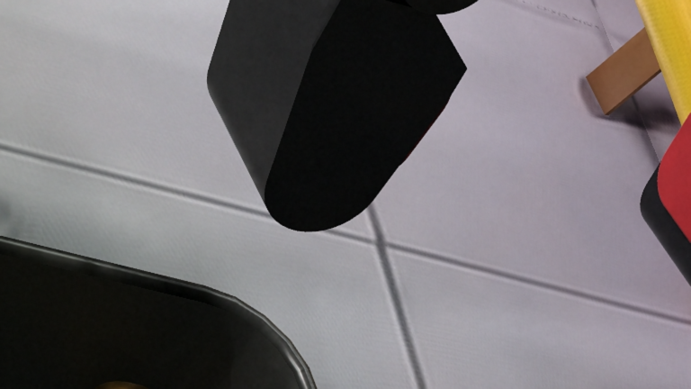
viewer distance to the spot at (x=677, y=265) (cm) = 50.5
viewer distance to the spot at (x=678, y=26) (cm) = 75.2
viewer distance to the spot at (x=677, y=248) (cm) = 50.3
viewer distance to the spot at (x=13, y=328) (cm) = 57.5
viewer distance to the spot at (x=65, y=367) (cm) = 59.1
